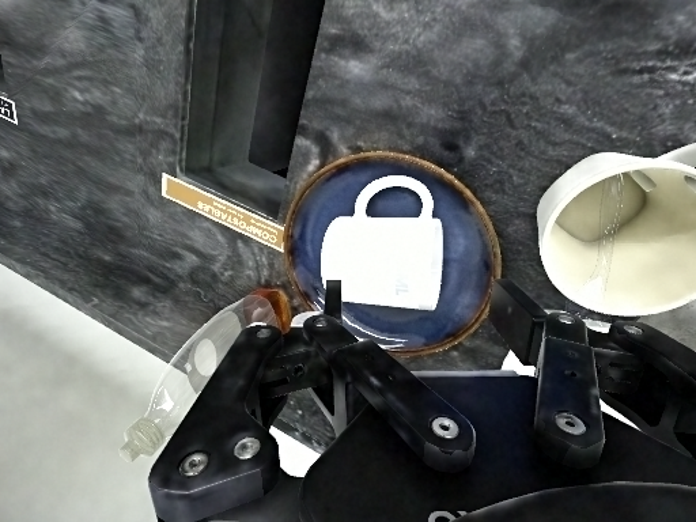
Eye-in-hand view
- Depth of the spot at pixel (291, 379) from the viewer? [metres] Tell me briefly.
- 0.116 m from the camera.
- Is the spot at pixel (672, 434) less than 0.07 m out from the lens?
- No.
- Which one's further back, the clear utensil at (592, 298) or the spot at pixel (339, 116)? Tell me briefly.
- Farther: the spot at pixel (339, 116)
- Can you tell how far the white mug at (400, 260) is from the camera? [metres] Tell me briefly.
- Maybe 0.285 m.
